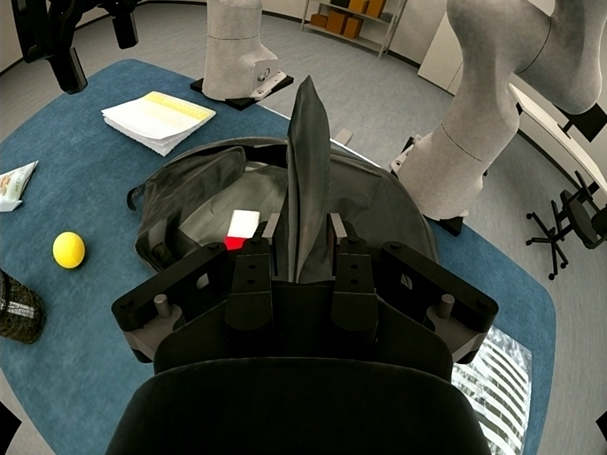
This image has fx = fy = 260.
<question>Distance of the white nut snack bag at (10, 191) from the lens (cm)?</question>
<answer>27.8</answer>
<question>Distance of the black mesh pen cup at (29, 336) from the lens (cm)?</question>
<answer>19.2</answer>
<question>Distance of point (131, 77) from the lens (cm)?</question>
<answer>55.0</answer>
